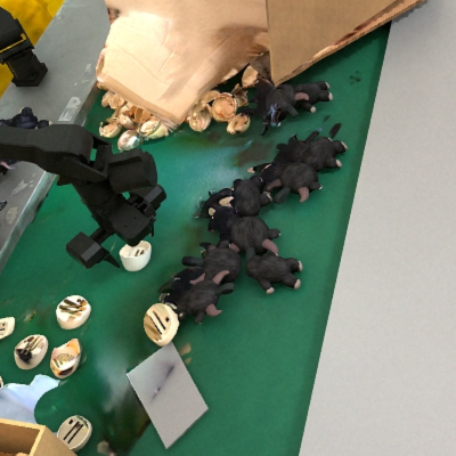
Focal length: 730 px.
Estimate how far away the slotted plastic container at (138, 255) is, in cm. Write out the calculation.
True size: about 5.1 cm
Endpoints: (122, 259), (150, 253)
Size in the image = sqrt((150 - 122)^2 + (259 - 253)^2) = 29 px
Depth = focal length * true size / size in the image = 730 * 5.1 / 29 = 128.4 cm
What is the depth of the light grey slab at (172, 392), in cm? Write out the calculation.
True size: about 8.3 cm
Endpoints: (144, 408), (193, 381)
Size in the image = sqrt((193 - 144)^2 + (408 - 381)^2) = 56 px
Depth = focal length * true size / size in the image = 730 * 8.3 / 56 = 108.2 cm
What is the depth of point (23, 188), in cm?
147.1
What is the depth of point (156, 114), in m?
1.476
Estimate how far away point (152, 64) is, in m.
1.415
